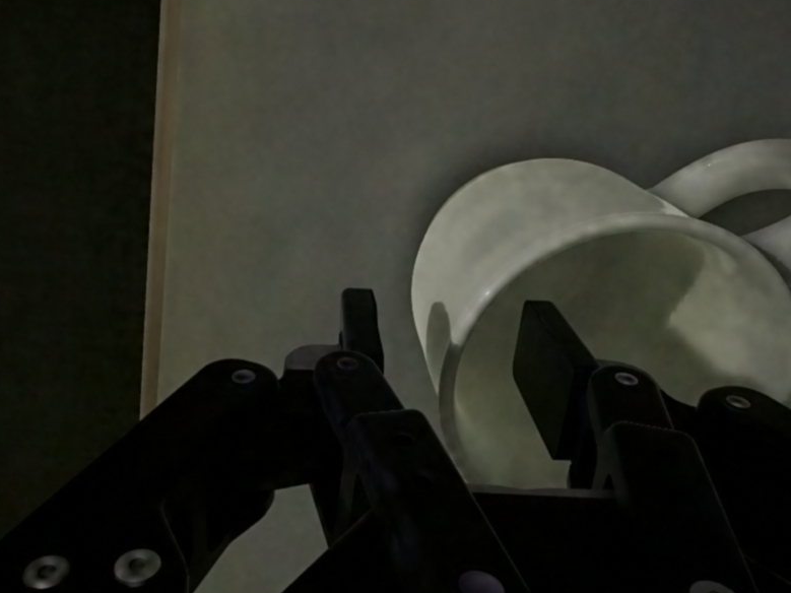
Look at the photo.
Taken left-right from the claw, the spot at (577, 41) is located 5.4 centimetres right.
Along the tool axis, the spot at (577, 41) sits beyond the tool tip by 8.5 centimetres.
Right now, the spot at (165, 378) is 13.9 centimetres from the gripper tips.
The spot at (297, 502) lies roughly 15.4 centimetres from the fingertips.
